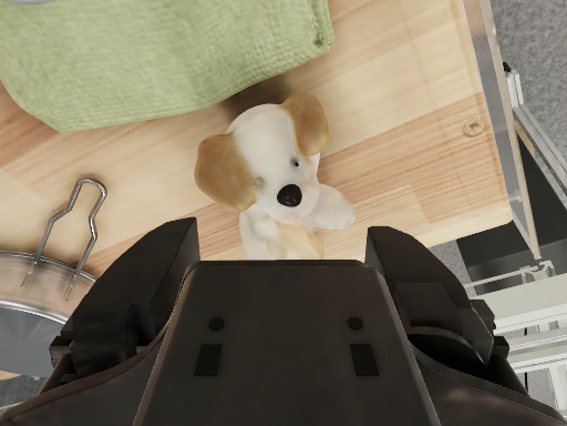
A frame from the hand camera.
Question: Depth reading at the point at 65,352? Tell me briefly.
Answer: The point at 65,352 sits 88 mm from the camera.

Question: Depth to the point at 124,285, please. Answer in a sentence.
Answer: From the lens, the point at 124,285 is about 90 mm away.

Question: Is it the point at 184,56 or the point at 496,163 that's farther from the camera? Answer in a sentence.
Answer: Of the pair the point at 184,56 and the point at 496,163, the one farther out is the point at 496,163.

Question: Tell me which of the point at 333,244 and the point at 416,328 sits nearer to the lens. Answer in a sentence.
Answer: Of the two, the point at 333,244 and the point at 416,328, the one nearest the camera is the point at 416,328.

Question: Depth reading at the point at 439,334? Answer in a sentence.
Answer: The camera sees the point at 439,334 at a depth of 74 mm.

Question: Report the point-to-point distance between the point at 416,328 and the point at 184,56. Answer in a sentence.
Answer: The straight-line distance between the point at 416,328 and the point at 184,56 is 100 mm.

